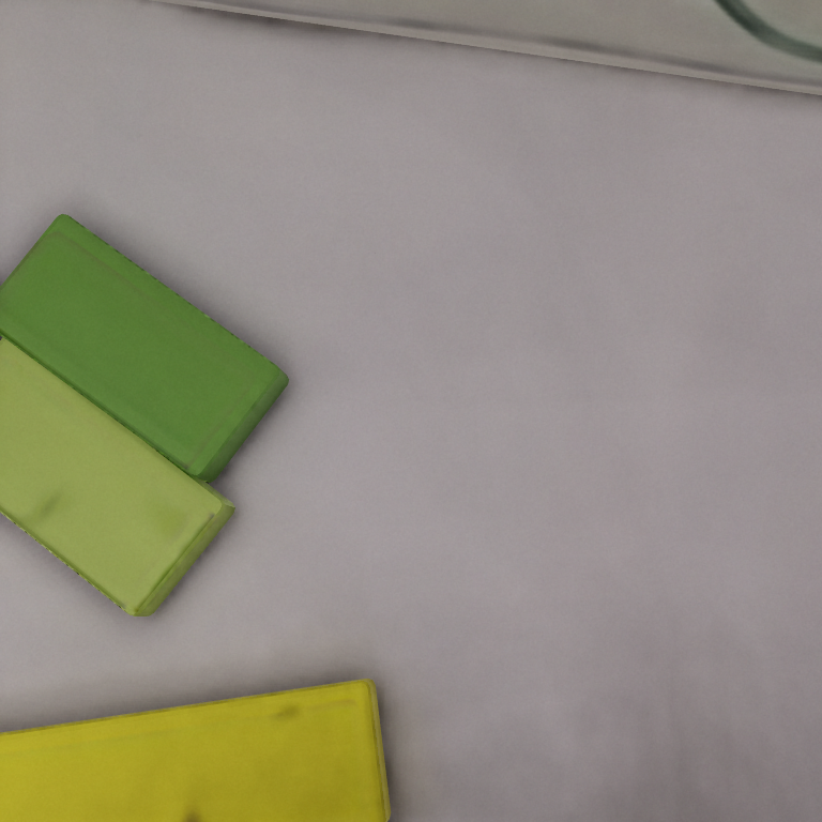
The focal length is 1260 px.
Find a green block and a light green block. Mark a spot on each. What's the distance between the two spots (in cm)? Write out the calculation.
Green block: pixel (138, 376), depth ≈ 26.9 cm
Light green block: pixel (158, 521), depth ≈ 26.6 cm
Offset across the image ≈ 3.1 cm
Depth offset = 26.9 − 26.6 = 0.3 cm
Straight-line distance = √(offset across the image² + depth offset²) = √(3.1² + 0.3²) = 3.1 cm
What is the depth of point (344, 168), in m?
0.291
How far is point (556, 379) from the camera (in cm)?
28.5
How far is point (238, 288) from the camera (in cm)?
28.7
